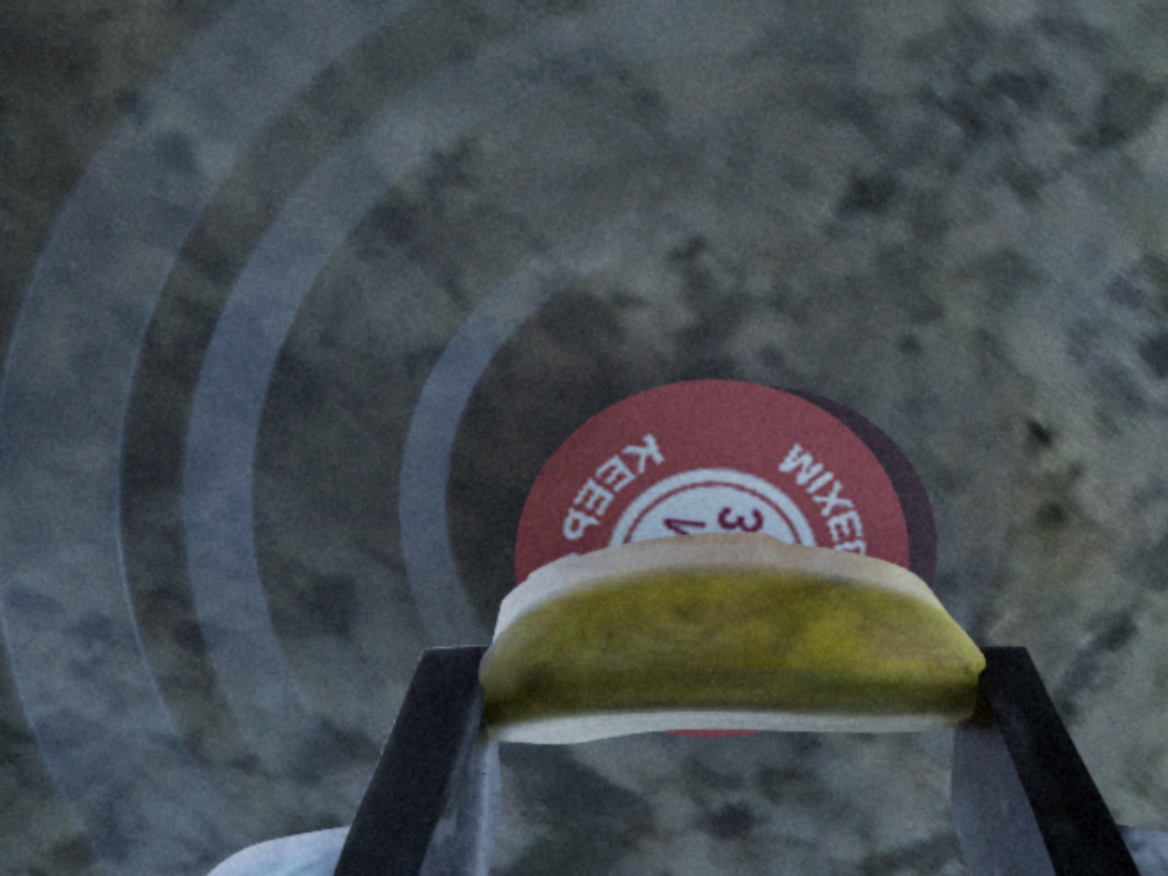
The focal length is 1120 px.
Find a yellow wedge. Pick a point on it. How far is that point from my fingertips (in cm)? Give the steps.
Where the fingertips would meet: at (723, 712), depth ≈ 12.6 cm
Yellow wedge: at (598, 643), depth ≈ 10.9 cm
Forward = object depth - fingertip depth = 10.9 - 12.6 = -1.7 cm
Right of the fingertips ≈ -1.3 cm
Down from the fingertips ≈ -1.2 cm
Total distance = sqrt(forward^2 + right^2 + down^2) = sqrt((-1.7)^2 + (-1.3)^2 + (-1.2)^2) = 2.5 cm
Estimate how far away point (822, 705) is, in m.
0.108
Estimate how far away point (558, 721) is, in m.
0.109
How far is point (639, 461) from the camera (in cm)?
14.5
